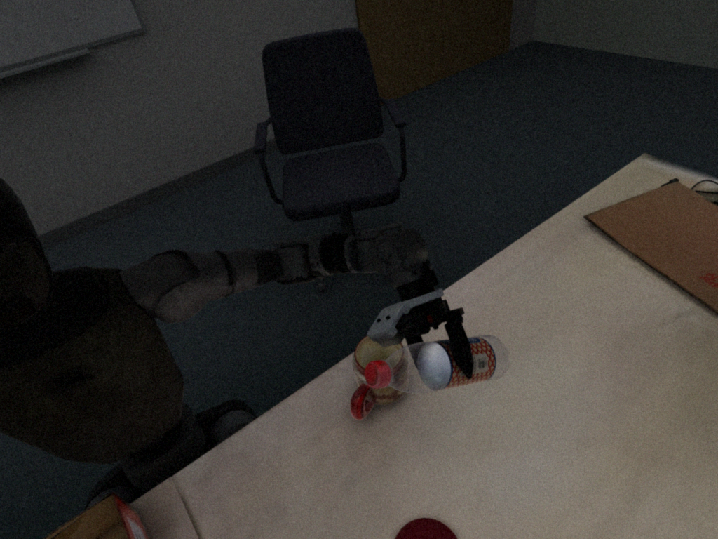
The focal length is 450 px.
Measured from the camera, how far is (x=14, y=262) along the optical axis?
1.353 ft

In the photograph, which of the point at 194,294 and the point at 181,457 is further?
the point at 181,457

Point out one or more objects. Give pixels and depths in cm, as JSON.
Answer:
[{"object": "brown document envelope", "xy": [688, 260], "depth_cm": 88.0}, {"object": "clear water bottle", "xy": [437, 360], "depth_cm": 55.7}]

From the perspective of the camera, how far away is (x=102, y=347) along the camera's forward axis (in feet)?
1.714

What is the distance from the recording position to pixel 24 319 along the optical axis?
0.450 m

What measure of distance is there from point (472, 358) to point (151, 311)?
16.11 inches

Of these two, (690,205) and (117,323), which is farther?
(690,205)

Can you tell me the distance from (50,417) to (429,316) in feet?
1.521

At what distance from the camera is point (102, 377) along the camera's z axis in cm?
53.3

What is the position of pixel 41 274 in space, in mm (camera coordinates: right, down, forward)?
(-307, 4, 436)

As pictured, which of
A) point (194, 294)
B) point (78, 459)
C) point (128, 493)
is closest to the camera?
point (194, 294)

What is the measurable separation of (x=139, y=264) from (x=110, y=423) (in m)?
0.214

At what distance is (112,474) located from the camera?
781 mm

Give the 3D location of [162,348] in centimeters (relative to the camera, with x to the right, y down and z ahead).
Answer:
(-25.8, 10.4, 59.2)

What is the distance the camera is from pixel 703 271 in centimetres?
85.5

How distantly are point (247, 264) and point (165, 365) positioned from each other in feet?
0.571

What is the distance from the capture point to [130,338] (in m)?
0.541

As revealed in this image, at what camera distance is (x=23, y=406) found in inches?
19.59
